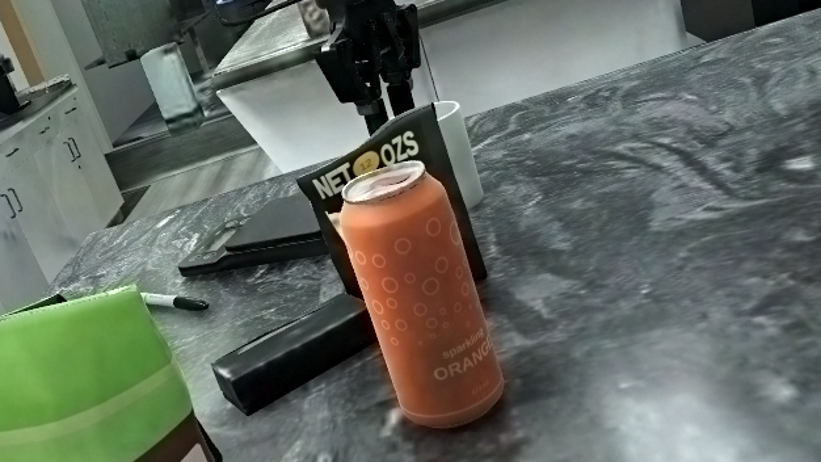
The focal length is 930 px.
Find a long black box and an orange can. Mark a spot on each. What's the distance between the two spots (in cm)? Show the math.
Long black box: at (265, 362), depth ≈ 66.8 cm
Orange can: at (409, 252), depth ≈ 51.9 cm
Gap in the image plane ≈ 11.7 cm
Depth gap = 66.8 − 51.9 = 14.9 cm
Total distance = √(gap in the image plane² + depth gap²) = √(11.7² + 14.9²) = 18.9 cm
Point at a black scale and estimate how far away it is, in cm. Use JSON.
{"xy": [243, 243], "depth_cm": 94.8}
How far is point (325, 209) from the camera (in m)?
0.719
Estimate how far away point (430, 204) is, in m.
0.518
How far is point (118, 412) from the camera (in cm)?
40.8
